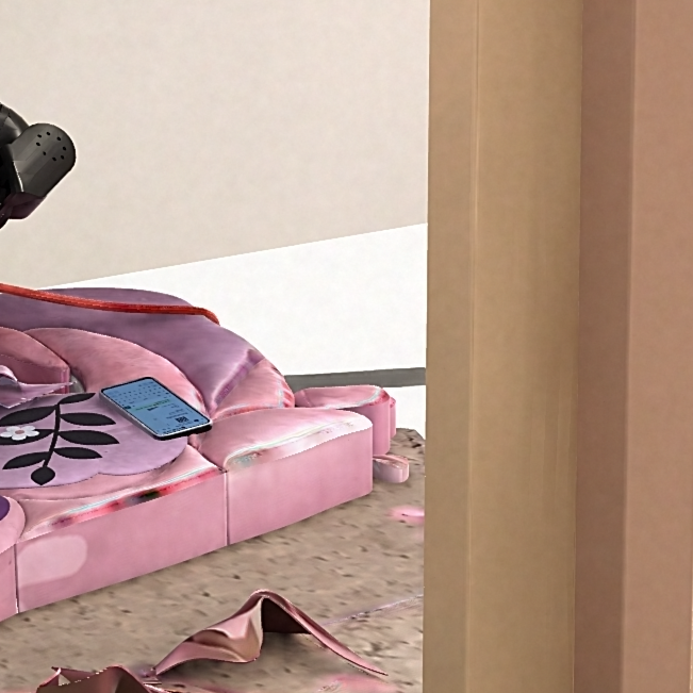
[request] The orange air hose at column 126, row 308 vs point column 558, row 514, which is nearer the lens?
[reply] point column 558, row 514
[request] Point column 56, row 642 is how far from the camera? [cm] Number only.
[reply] 357
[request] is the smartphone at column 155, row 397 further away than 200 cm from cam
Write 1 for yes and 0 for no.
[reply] 1
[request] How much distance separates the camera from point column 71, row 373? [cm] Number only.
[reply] 417
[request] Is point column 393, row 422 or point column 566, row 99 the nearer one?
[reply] point column 566, row 99
